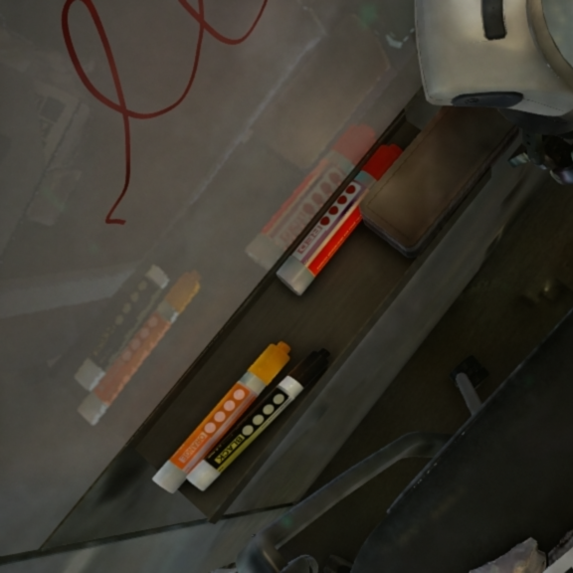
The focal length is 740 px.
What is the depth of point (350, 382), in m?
1.050
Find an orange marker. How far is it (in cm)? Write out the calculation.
Location: (173, 471)
Opposite edges: (161, 487), (257, 377)
Size in the image = sqrt((257 - 161)^2 + (487 - 377)^2) = 146 px
Real size ≈ 9.4 cm
Distance from the camera = focal length * real size / size in the image = 740 * 9.4 / 146 = 47.6 cm
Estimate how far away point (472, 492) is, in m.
0.617
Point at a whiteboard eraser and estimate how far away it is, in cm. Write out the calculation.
Location: (442, 177)
Opposite edges: (407, 147), (465, 195)
Size in the image = sqrt((465 - 407)^2 + (195 - 147)^2) = 75 px
Real size ≈ 5.3 cm
Distance from the camera = focal length * real size / size in the image = 740 * 5.3 / 75 = 52.3 cm
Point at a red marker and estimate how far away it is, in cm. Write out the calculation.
Location: (338, 224)
Opposite edges: (286, 286), (373, 178)
Size in the image = sqrt((373 - 286)^2 + (286 - 178)^2) = 139 px
Real size ≈ 9.9 cm
Distance from the camera = focal length * real size / size in the image = 740 * 9.9 / 139 = 52.7 cm
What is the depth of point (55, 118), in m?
0.260
